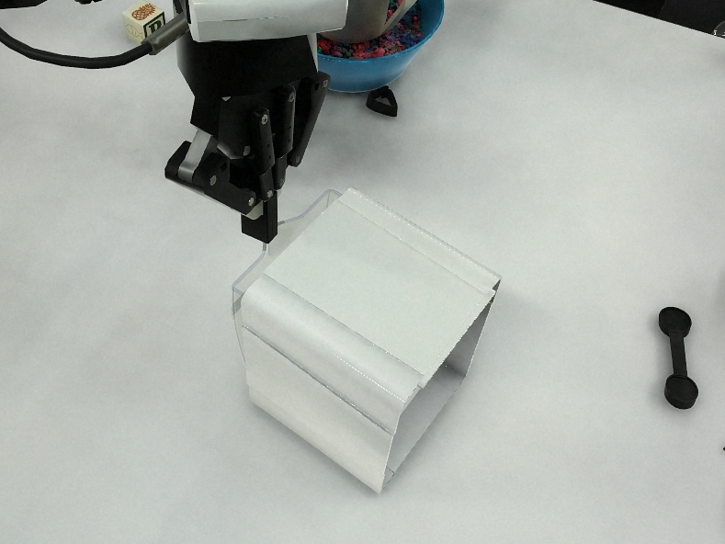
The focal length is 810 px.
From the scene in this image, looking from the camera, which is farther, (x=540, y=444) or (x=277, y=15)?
(x=540, y=444)

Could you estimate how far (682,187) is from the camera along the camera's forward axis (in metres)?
0.74

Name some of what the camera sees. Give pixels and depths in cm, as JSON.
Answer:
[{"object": "white box", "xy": [385, 343], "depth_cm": 46.2}, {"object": "blue bowl", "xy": [351, 80], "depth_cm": 74.9}]

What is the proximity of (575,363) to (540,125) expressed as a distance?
10.14 inches

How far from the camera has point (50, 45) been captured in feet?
2.58

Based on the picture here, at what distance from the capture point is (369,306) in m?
0.47

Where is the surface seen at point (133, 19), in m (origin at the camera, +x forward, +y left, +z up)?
(0.774, 0.220, 0.243)

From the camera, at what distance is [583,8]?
0.89 metres

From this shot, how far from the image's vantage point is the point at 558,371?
622 millimetres

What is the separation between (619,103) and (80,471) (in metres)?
0.60

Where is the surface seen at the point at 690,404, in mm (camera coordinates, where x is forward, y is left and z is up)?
(607, -244, -99)

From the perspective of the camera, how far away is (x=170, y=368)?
598 mm

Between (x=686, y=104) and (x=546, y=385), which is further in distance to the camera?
(x=686, y=104)

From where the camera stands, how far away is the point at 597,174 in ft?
2.44

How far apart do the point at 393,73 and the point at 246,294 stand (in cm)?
36.5

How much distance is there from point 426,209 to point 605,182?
171 millimetres

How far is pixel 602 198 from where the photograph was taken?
2.390 feet

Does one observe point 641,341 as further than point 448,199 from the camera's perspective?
No
